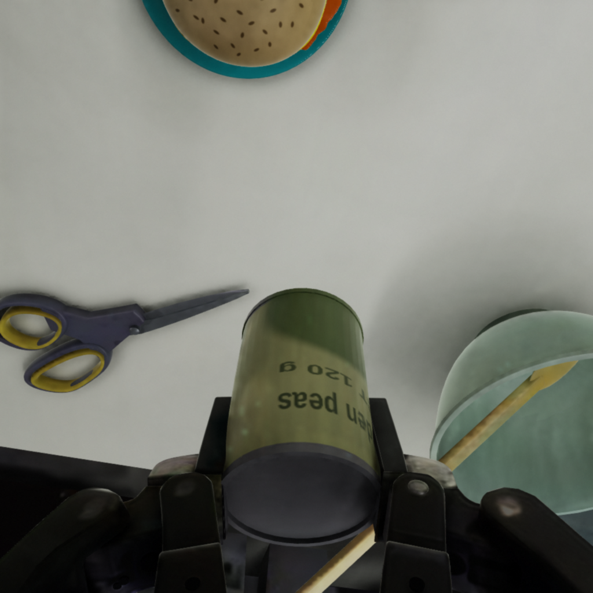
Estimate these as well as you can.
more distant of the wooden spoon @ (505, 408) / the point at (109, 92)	The wooden spoon @ (505, 408).
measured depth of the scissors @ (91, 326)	37.1 centimeters.
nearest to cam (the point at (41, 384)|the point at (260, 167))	The point at (260, 167).
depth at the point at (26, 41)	26.3 centimeters.
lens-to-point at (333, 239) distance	33.4 centimeters.
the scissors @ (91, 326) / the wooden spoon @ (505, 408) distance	29.1 centimeters.
